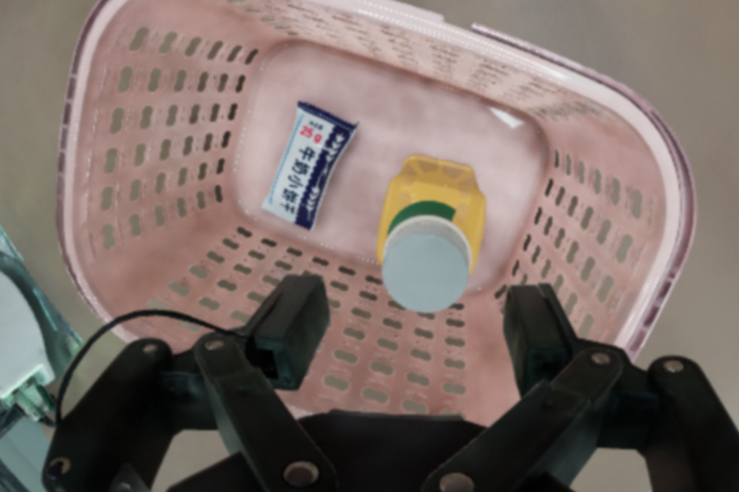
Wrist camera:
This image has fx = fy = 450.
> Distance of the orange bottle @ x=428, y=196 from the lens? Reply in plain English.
The depth is 23.1 centimeters.
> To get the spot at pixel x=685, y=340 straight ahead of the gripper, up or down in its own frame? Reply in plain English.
In gripper coordinates, pointing straight at the spot at pixel x=685, y=340 requires the gripper to move down.
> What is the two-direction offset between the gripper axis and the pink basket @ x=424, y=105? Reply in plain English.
To center the pink basket @ x=424, y=105 on the tool axis, the gripper moves 0.5 centimeters to the left and 6.8 centimeters up.
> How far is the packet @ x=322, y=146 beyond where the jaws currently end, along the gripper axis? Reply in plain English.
Estimated 15.3 centimeters.
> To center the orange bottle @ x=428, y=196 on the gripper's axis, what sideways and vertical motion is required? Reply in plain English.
0.2 centimeters to the right and 2.4 centimeters up should do it.
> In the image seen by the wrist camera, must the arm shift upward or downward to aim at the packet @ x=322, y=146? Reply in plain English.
Shift up.
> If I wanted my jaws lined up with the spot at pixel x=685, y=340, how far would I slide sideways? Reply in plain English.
It's 24.4 centimeters to the right.
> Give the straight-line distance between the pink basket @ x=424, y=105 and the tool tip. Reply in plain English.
18.7 centimeters in a straight line.
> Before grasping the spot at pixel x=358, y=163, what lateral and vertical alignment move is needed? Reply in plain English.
Approximately 5.6 centimeters to the left and 2.5 centimeters up.
